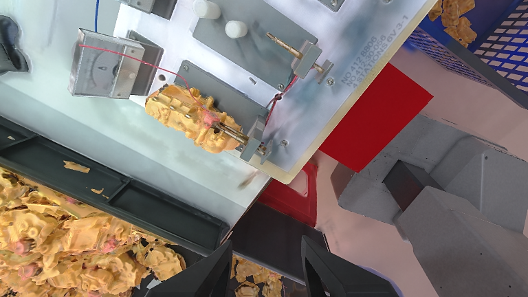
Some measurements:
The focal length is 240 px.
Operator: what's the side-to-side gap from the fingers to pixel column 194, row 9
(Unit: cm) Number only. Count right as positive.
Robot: -6.2
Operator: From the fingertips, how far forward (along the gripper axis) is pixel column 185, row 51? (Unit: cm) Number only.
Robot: 15.6
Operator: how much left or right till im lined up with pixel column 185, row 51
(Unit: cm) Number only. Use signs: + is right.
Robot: -9.3
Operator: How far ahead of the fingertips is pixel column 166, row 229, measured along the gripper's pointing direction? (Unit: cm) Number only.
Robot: 20.2
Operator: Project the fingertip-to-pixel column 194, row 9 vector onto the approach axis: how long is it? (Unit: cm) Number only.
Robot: 8.8
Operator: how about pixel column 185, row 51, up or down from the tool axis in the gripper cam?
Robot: up
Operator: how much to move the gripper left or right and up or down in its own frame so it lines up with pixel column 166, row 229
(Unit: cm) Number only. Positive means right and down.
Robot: -16.3, 12.1
